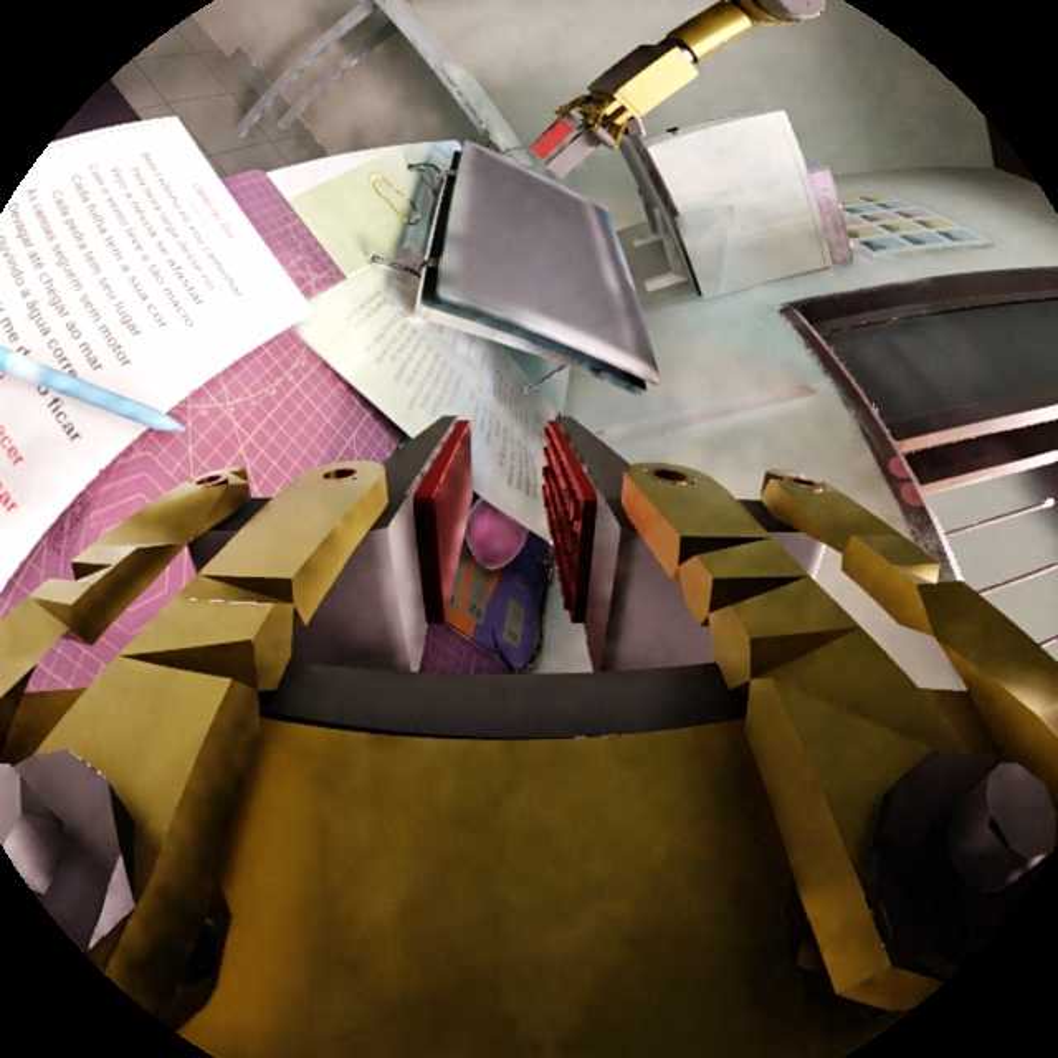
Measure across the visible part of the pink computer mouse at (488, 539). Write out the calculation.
True size ≈ 4.2 cm
Edges: (476, 558), (505, 514)
Size in the image = sqrt((505 - 476)^2 + (558 - 514)^2) = 53 px
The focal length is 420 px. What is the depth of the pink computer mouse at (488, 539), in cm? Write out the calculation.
Depth = focal length * true size / size in the image = 420 * 4.2 / 53 = 33.3 cm
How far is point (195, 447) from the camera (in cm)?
15.8
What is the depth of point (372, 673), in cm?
2.4
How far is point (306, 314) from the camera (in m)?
0.218
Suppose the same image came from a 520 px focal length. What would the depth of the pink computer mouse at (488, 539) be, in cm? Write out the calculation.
Depth = focal length * true size / size in the image = 520 * 4.2 / 53 = 41.2 cm
